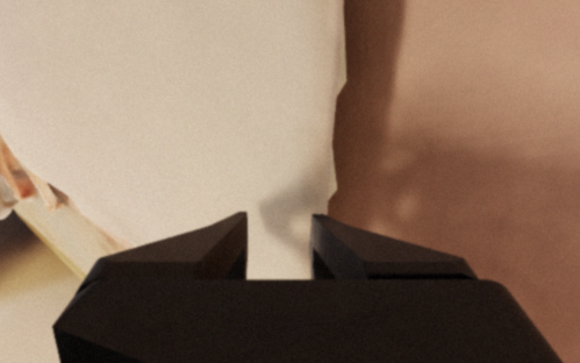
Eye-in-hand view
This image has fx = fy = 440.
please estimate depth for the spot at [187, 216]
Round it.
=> Approx. 19 centimetres.
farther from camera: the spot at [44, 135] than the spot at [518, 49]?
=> Yep.
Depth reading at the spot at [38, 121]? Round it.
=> Approx. 22 centimetres.
